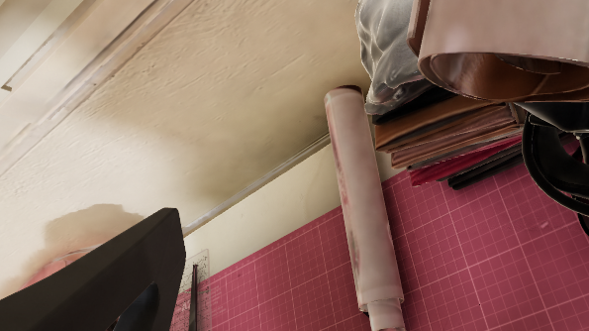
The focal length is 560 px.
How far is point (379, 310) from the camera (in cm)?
47.1
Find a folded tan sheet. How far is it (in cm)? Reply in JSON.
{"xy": [394, 131], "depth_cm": 43.5}
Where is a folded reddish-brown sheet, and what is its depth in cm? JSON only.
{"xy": [508, 113], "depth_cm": 38.6}
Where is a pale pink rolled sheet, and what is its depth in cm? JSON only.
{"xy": [371, 291], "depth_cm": 47.9}
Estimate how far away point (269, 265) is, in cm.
62.1
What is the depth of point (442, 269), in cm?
48.5
